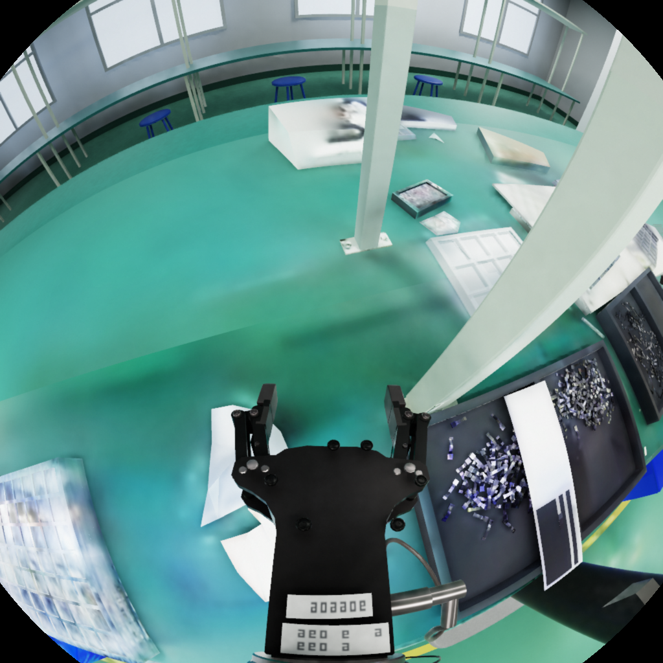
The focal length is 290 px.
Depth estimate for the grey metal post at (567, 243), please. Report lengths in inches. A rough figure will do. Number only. 4
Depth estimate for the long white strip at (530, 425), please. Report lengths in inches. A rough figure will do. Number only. 13
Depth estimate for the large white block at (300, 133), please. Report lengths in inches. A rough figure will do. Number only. 22
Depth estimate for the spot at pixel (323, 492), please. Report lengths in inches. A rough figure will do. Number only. 4
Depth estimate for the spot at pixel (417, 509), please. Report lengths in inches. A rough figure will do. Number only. 12
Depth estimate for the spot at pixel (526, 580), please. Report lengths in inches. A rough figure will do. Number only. 9
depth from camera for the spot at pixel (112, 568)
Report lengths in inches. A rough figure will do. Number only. 9
